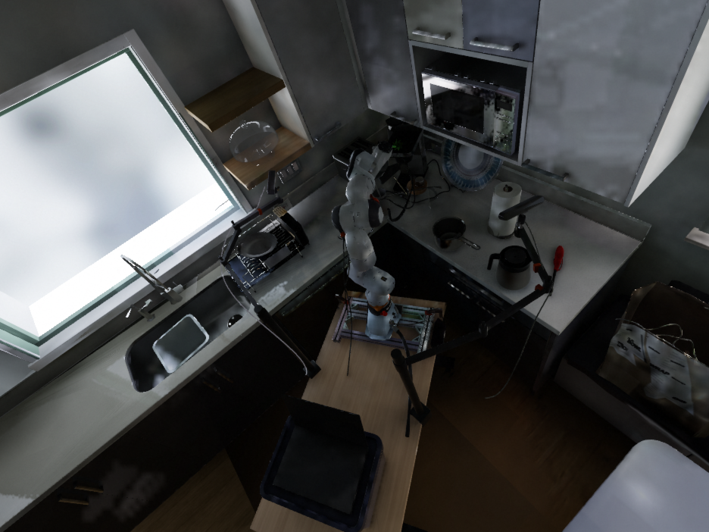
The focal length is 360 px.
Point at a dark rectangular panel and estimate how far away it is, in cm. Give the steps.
Position in the image: (327, 440)
Edges: (304, 496), (328, 406)
Apparent size = √((328 - 304)² + (496 - 406)²) = 93 px
Actual size ≈ 34.9 cm
Distance = focal length × actual size / apparent size = 360 × 34.9 / 93 = 135.1 cm
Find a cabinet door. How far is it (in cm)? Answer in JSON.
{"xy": [323, 101], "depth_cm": 189.7}
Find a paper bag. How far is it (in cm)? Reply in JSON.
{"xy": [682, 363], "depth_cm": 130.4}
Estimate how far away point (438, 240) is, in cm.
189.9
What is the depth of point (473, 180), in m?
2.128
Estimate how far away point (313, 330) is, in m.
2.339
